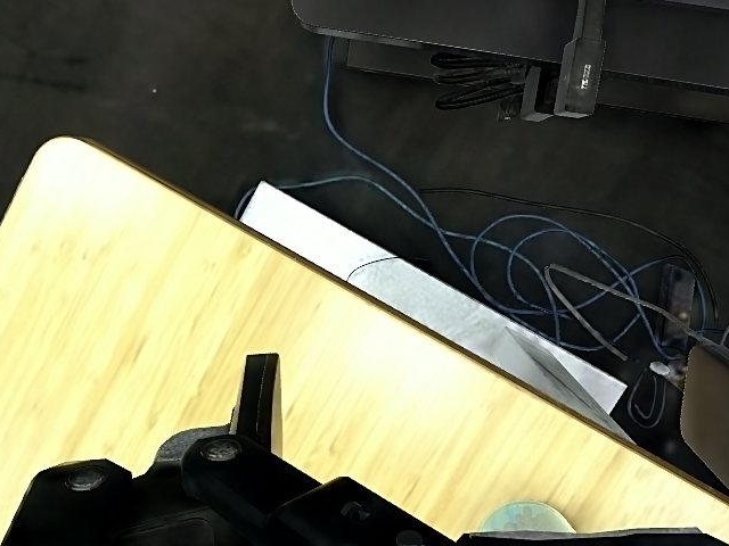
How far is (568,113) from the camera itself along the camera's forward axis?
1.394 ft

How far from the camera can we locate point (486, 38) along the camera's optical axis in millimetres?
455

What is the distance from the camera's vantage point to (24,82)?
1.187 meters

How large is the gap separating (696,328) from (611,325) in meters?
0.135

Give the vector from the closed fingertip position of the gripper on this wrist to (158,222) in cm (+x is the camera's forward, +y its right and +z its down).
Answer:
(23.7, -13.8, -4.9)

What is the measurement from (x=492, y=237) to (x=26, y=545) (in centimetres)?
114.8

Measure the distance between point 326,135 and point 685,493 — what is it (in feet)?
2.859

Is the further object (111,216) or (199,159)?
(199,159)

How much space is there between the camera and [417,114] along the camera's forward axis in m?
1.182

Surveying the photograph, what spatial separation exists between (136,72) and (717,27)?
0.943 meters

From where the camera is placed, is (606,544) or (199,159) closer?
(606,544)

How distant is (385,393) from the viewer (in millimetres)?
420

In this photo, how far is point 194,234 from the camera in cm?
40.9

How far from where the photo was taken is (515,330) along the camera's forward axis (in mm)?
1196

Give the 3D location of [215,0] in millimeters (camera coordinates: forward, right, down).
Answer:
(1163, -233, -427)

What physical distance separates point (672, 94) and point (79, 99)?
91.7 centimetres

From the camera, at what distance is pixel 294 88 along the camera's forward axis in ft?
3.870

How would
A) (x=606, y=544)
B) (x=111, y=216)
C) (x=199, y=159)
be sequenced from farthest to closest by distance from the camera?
(x=199, y=159) > (x=111, y=216) > (x=606, y=544)

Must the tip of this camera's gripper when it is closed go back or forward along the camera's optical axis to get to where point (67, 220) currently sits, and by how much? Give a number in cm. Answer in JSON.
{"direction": "forward", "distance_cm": 23.8}

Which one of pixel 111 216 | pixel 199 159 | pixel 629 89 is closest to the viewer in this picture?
pixel 111 216

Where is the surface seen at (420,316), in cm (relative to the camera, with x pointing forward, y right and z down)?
(119.6, 9.0, 7.0)

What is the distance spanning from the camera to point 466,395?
1.374 ft

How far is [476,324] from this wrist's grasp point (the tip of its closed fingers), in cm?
103.8

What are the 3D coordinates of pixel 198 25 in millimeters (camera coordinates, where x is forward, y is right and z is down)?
(1169, -261, -390)

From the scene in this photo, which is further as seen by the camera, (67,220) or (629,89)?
(629,89)

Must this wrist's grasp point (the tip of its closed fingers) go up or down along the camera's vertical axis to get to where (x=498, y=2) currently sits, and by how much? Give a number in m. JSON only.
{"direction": "up", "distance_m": 0.184}

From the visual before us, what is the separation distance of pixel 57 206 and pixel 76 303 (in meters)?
0.055
